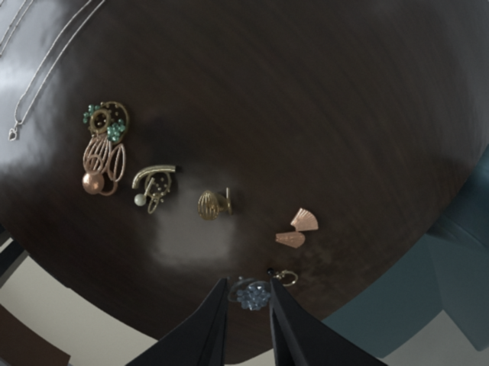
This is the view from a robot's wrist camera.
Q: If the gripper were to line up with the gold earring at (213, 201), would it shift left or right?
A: left
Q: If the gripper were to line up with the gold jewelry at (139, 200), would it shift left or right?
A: left
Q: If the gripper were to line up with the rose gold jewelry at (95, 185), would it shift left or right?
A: left
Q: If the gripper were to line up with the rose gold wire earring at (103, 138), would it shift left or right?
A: left
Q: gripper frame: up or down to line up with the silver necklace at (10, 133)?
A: up
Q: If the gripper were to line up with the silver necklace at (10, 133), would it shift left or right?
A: left
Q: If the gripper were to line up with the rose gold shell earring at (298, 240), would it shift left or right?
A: right
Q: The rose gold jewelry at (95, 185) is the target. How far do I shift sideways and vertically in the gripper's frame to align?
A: left 94 mm and up 42 mm
